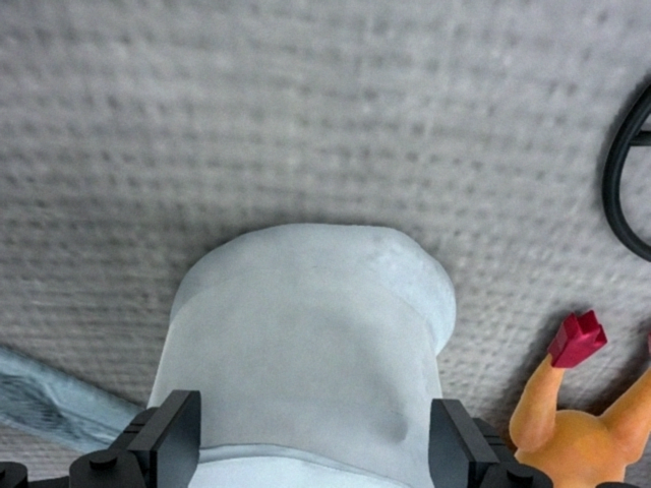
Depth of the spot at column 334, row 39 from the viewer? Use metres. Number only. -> 0.159
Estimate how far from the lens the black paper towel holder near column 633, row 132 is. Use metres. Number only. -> 0.173
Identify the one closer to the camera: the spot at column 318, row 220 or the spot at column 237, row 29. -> spot at column 237, row 29
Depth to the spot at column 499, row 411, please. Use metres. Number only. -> 0.318
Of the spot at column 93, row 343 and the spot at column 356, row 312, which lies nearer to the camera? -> spot at column 356, row 312
